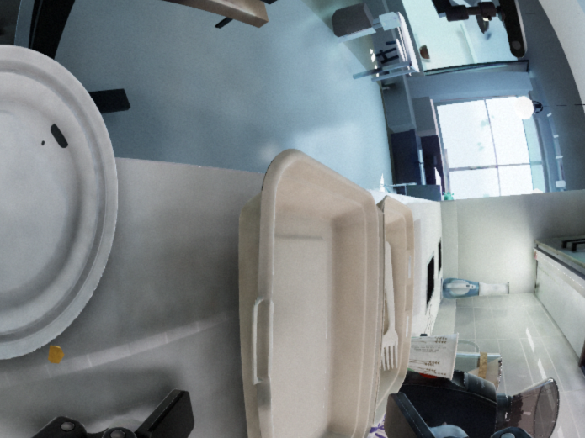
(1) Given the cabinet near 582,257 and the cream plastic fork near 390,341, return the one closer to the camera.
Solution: The cream plastic fork.
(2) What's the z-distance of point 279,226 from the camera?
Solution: 15 centimeters.
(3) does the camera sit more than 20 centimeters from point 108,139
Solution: No.
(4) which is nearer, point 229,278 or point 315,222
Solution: Point 229,278.
